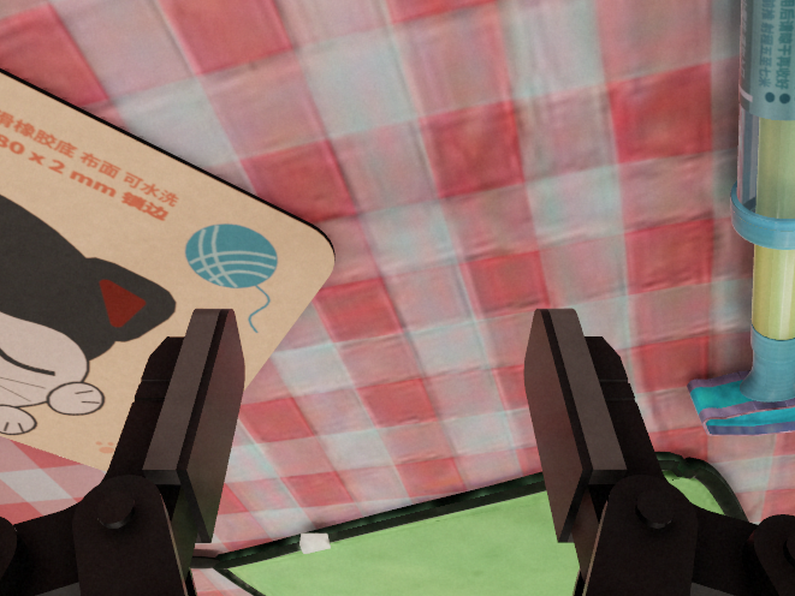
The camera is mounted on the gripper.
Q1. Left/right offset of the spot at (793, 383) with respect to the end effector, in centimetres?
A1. Right 15.6 cm

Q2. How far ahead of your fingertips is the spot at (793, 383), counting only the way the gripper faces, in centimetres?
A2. 7.6 cm

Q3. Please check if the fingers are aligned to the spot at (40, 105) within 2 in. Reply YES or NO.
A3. NO

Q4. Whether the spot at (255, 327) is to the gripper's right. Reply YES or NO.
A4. NO

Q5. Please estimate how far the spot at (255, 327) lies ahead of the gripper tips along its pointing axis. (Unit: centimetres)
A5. 10.3 cm

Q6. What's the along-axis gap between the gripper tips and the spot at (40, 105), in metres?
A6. 0.106 m

